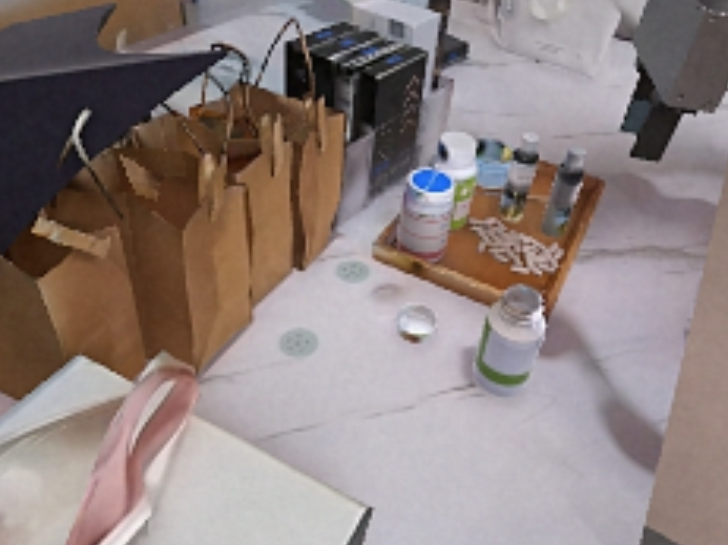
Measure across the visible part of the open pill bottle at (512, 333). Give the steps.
Real span ≈ 9.7 cm
Opposite edges: (493, 393), (528, 287)
Apparent span = sqrt((528 - 493)^2 + (393 - 287)^2) = 112 px
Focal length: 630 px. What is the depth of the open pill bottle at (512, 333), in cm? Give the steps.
Depth = focal length * real span / apparent span = 630 * 9.7 / 112 = 54.6 cm
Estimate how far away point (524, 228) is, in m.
0.73
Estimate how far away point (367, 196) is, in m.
0.73
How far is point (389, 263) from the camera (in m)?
0.66
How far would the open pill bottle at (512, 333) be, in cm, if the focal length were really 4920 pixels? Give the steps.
Depth = focal length * real span / apparent span = 4920 * 9.7 / 112 = 426.1 cm
